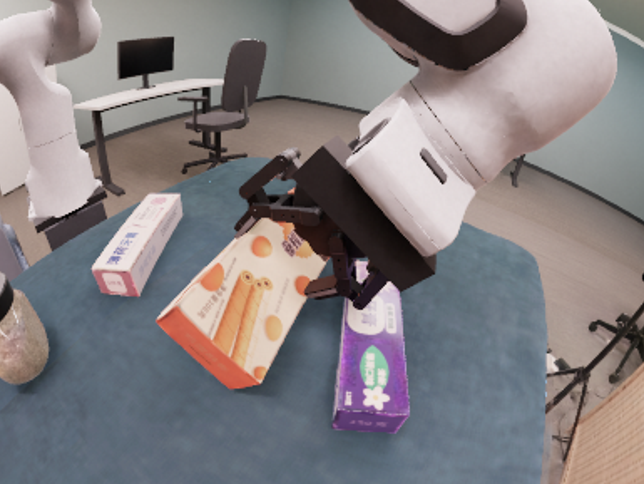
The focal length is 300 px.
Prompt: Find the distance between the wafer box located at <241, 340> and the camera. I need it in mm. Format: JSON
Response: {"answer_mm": 222}

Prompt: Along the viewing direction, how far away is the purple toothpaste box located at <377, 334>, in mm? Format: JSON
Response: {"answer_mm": 263}

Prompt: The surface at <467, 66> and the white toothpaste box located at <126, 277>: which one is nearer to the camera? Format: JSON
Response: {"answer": "surface at <467, 66>"}

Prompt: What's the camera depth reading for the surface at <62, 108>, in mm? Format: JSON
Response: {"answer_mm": 367}

